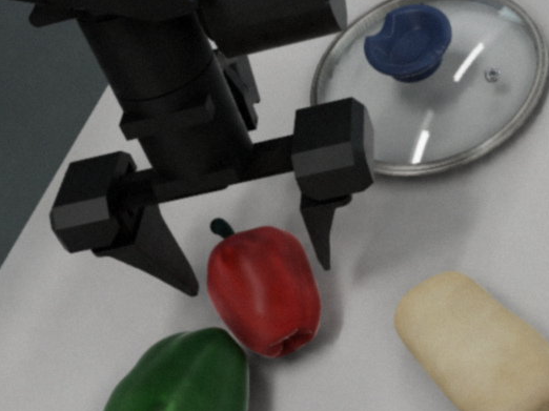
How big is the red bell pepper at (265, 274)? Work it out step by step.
Real size: about 7.9 cm
Endpoints: (259, 353), (269, 226)
Apparent size = sqrt((269 - 259)^2 + (353 - 226)^2) = 127 px
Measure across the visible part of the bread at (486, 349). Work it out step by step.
Real size: about 6.0 cm
Endpoints: (443, 393), (519, 317)
Apparent size = sqrt((519 - 443)^2 + (393 - 317)^2) = 107 px
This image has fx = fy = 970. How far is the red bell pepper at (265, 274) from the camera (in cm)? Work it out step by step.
Distance = focal length * real size / apparent size = 970 * 7.9 / 127 = 60.3 cm
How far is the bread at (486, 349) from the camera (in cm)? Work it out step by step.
Distance = focal length * real size / apparent size = 970 * 6.0 / 107 = 54.4 cm
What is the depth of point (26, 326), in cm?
68.8
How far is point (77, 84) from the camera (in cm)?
194.5
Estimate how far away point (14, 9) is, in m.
2.126
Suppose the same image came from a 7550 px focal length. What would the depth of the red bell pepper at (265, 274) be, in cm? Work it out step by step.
Distance = focal length * real size / apparent size = 7550 * 7.9 / 127 = 469.6 cm
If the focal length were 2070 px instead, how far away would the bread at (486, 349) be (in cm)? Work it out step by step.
Distance = focal length * real size / apparent size = 2070 * 6.0 / 107 = 116.1 cm
